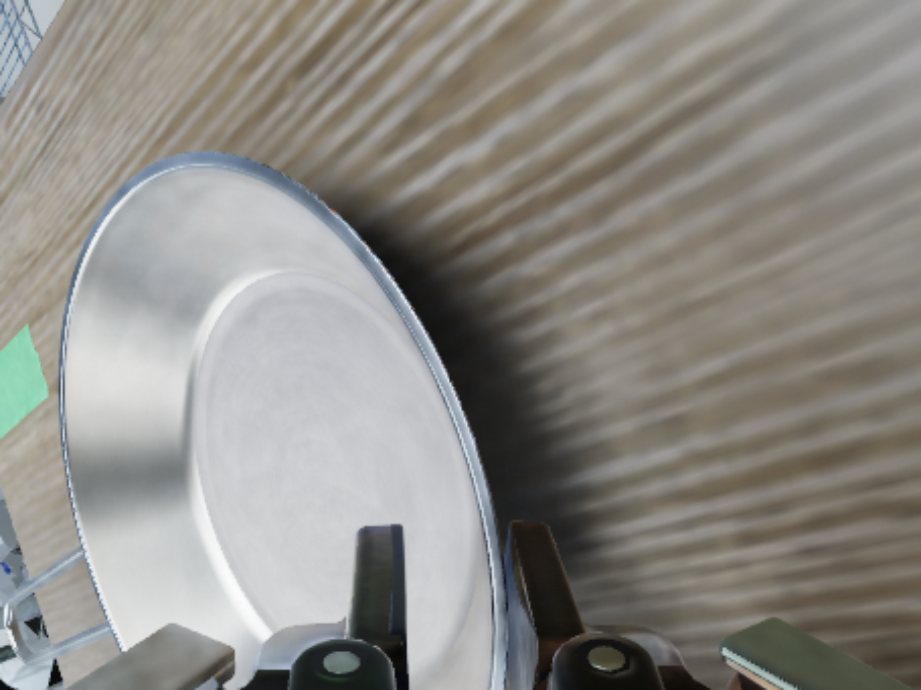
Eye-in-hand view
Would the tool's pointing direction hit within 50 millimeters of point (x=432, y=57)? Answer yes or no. No
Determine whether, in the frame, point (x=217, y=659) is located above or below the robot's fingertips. Below
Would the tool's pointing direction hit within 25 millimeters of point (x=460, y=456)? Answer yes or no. Yes
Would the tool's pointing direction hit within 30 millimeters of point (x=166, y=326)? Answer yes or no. No
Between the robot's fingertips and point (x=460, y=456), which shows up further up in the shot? Point (x=460, y=456)
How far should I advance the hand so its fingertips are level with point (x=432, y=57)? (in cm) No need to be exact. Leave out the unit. 3
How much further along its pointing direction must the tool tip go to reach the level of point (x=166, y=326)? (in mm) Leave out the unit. 73
